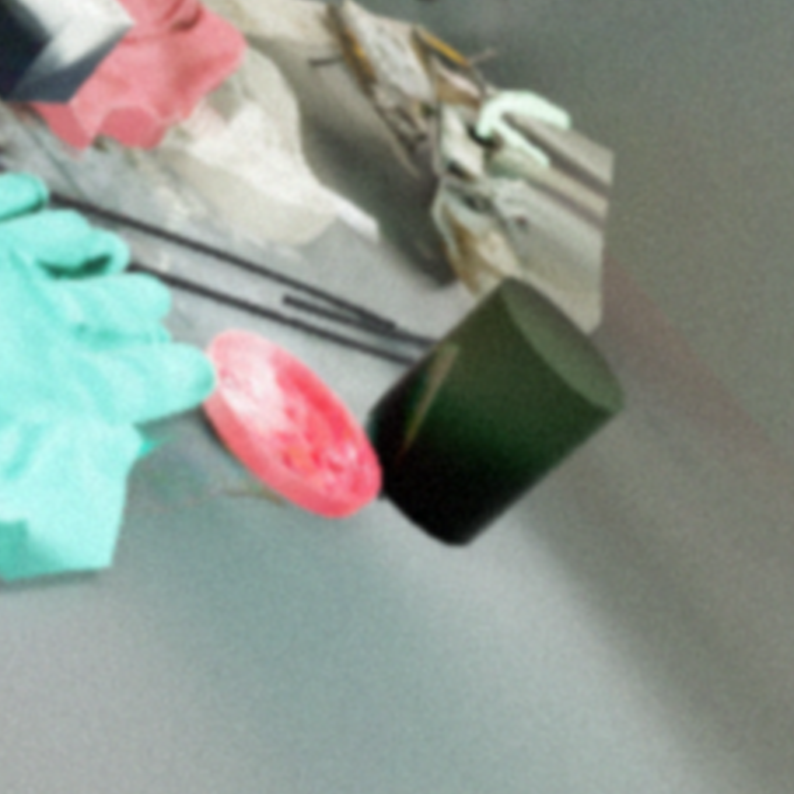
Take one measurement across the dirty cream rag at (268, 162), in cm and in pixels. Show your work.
Real size ≈ 10.5 cm
Edge pixels: (201, 98), (331, 223)
Size in the image = √((331 - 201)² + (223 - 98)²) = 180 px
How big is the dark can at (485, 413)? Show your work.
Real size ≈ 13.7 cm
Edge pixels: (388, 501), (580, 329)
Size in the image = √((580 - 388)² + (501 - 329)²) = 258 px
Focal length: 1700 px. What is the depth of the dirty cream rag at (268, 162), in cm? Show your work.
Depth = focal length · real size / size in the image = 1700 · 10.5 / 180 = 99.2 cm
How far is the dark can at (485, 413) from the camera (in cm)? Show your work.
Depth = focal length · real size / size in the image = 1700 · 13.7 / 258 = 90.3 cm
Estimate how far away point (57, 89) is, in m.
0.761
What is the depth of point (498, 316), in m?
0.830
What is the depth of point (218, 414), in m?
0.772
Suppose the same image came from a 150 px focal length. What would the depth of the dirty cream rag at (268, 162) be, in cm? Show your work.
Depth = focal length · real size / size in the image = 150 · 10.5 / 180 = 8.8 cm
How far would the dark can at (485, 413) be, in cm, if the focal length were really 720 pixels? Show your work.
Depth = focal length · real size / size in the image = 720 · 13.7 / 258 = 38.2 cm
